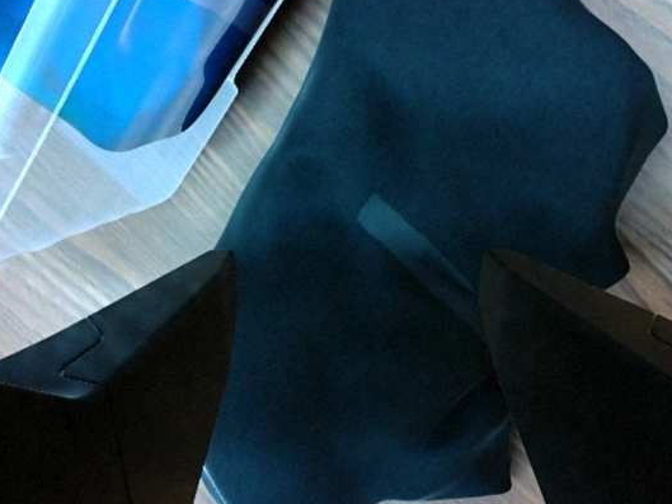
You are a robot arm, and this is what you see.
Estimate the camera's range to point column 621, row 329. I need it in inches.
2.8 in
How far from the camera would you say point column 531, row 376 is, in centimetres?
8.7 cm
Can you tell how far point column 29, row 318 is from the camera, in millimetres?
316 mm
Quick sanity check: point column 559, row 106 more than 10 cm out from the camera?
yes
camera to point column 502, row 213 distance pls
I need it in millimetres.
201 mm
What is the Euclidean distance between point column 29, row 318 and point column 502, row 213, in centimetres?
24.3 cm
